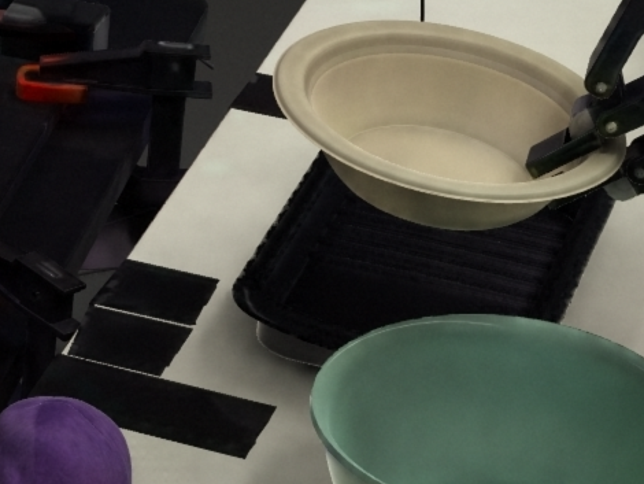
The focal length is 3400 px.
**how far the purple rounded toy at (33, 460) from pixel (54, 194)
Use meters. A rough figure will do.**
0.4 meters

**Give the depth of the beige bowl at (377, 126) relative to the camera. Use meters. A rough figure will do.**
1.5 meters

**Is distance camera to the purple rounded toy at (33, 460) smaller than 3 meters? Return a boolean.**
True

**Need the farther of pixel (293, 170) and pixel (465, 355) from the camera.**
Pixel (293, 170)

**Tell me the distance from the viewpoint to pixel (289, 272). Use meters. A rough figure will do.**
1.7 meters

